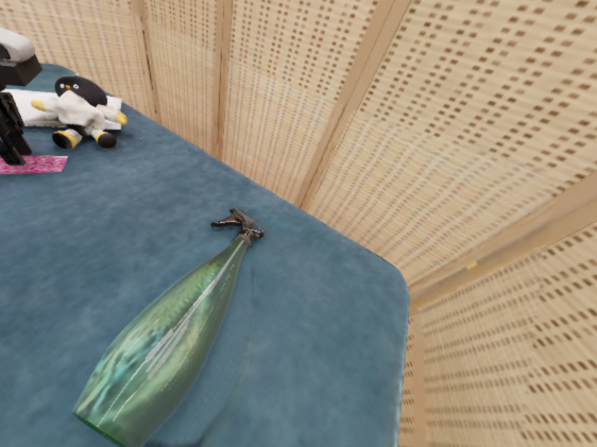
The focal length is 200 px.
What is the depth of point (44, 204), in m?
0.340
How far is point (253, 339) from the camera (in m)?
0.266
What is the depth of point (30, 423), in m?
0.182
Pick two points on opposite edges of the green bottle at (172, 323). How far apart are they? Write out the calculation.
True size ≈ 7.9 cm
Edges: (147, 305), (210, 350)
Size in pixels = √((210 - 147)² + (350 - 305)²) = 77 px
